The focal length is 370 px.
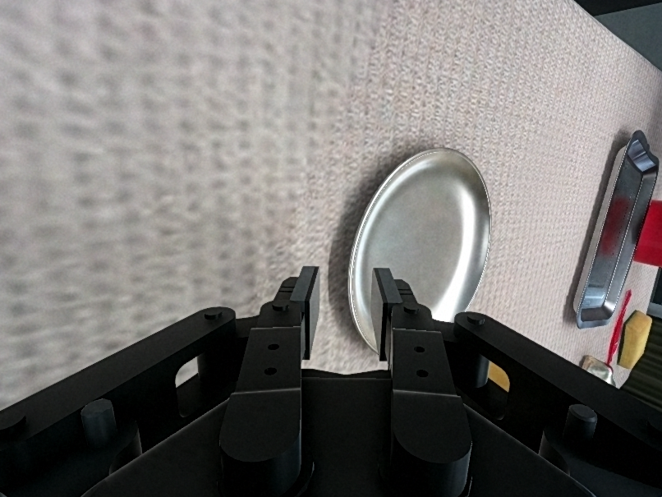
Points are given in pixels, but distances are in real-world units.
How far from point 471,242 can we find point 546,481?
234 millimetres

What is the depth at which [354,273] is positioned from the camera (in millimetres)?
208

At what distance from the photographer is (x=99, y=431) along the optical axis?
7.3 cm

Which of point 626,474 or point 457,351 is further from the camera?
point 457,351

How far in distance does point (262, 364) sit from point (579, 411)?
0.06 m

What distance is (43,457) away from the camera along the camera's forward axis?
69 mm

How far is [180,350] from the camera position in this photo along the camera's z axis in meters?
0.09

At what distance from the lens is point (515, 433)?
90mm

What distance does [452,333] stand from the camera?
4.32 inches

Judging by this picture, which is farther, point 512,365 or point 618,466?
point 512,365

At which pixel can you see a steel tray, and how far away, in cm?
(601, 284), 51.8 cm

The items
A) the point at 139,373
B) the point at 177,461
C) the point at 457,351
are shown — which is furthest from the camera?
the point at 457,351

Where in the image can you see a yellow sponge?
(632, 353)

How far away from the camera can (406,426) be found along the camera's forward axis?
5.8 centimetres

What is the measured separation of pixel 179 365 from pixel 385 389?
5.0 centimetres

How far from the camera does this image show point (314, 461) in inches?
2.45

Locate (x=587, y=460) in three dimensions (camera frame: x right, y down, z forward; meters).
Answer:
(0.050, 0.041, 0.068)

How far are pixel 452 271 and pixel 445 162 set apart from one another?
0.283 ft

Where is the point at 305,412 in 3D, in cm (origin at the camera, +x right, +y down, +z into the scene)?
(-0.5, 3.2, 7.3)
